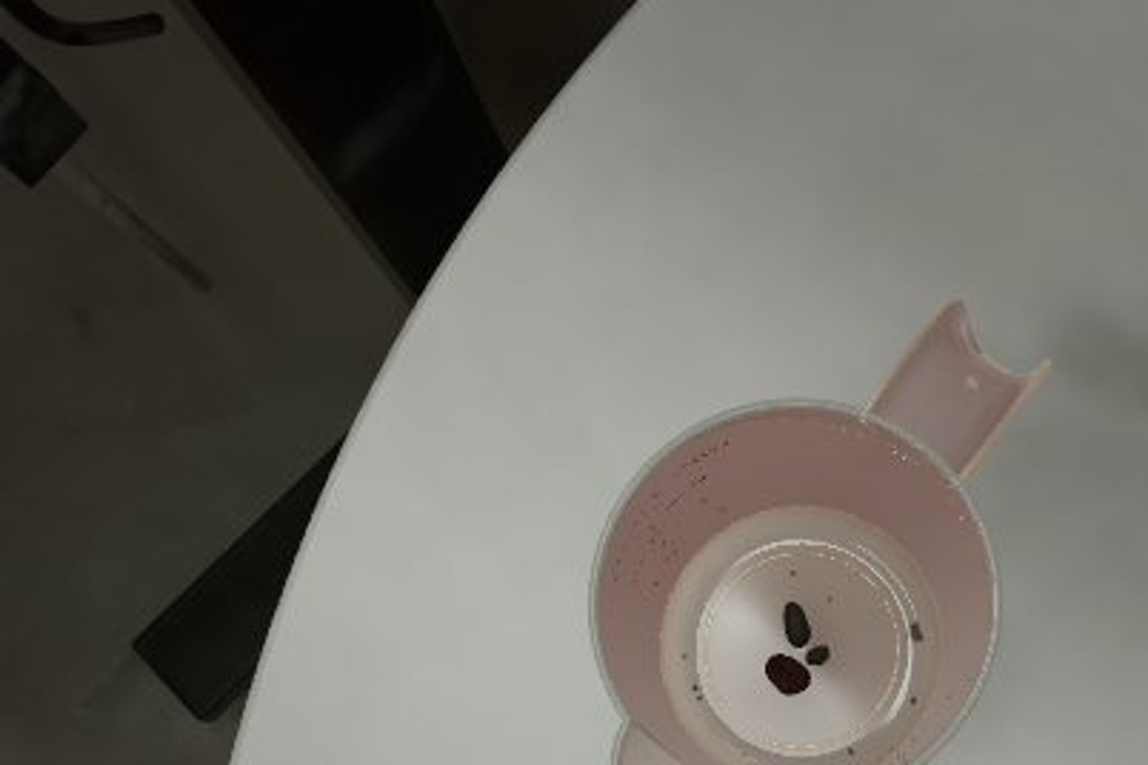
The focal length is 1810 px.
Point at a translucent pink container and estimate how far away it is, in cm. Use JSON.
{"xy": [752, 575], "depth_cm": 44.8}
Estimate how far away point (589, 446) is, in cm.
46.0
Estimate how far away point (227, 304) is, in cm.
125.4
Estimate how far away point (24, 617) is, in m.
1.213
